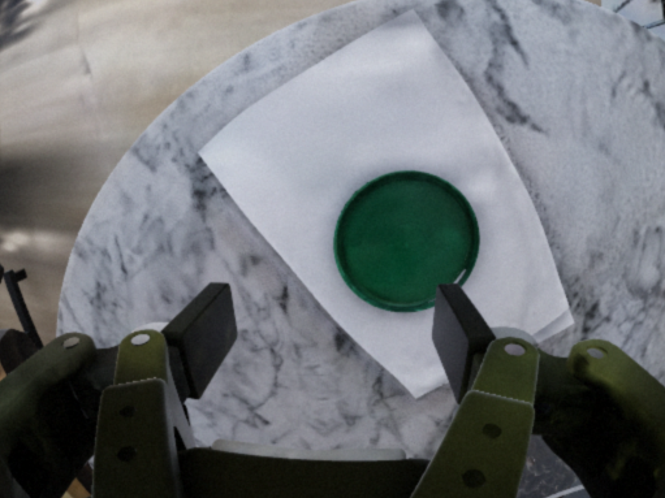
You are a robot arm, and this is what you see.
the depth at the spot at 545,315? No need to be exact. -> around 20cm
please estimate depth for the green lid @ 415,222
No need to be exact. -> around 19cm
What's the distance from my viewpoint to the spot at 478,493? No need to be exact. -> around 3cm
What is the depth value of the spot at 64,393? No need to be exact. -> around 6cm
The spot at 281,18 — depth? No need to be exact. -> around 81cm
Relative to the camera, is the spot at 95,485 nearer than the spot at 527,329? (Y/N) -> Y
